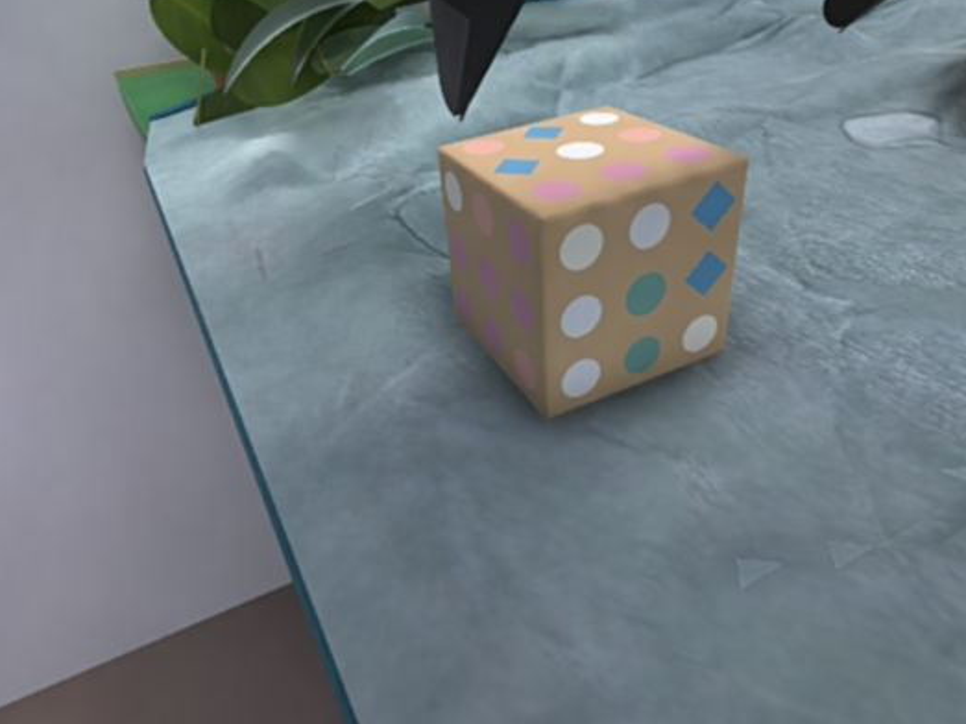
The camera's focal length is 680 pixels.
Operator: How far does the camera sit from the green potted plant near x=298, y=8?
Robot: 9.7 inches
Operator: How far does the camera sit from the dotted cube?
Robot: 6.1 inches
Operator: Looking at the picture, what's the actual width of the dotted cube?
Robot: 3.1 inches
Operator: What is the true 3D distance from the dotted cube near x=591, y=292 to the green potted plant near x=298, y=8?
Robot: 6.4 inches
